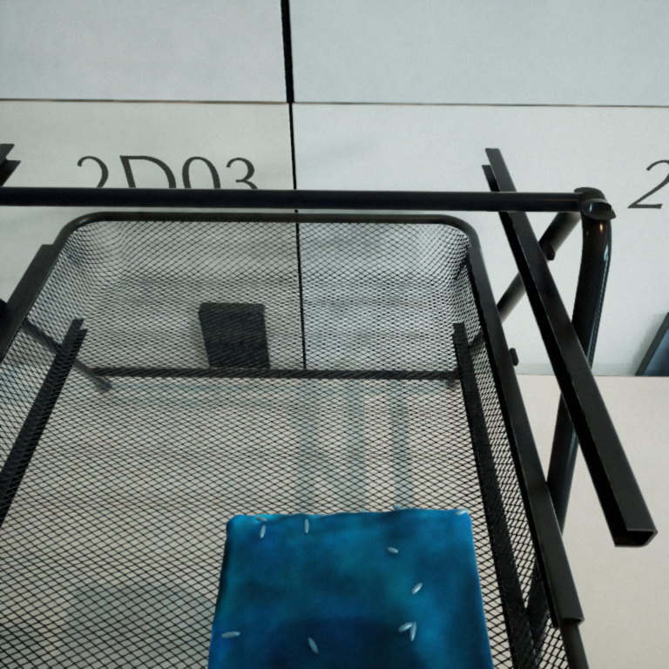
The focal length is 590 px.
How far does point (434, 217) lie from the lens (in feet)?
1.285

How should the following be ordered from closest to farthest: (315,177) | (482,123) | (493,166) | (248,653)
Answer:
1. (248,653)
2. (493,166)
3. (482,123)
4. (315,177)

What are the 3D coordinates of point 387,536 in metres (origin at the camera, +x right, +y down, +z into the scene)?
(0.012, 0.047, 0.138)

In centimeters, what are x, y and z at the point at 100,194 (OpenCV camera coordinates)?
(-8.9, -5.3, 22.4)

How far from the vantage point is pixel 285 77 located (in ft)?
1.157

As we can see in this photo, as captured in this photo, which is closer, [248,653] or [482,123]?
[248,653]

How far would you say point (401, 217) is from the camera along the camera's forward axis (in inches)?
15.44

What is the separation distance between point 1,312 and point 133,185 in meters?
0.128

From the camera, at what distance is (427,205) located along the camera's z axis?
0.222 meters

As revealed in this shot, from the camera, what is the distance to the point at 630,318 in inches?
18.71

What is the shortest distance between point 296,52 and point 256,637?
0.312 m

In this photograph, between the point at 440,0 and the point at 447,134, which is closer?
the point at 440,0

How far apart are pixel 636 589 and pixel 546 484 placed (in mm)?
177

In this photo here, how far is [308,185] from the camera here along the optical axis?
15.74 inches

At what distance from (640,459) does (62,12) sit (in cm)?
47.3

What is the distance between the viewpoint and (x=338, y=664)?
11.9cm

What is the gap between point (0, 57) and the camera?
1.138ft
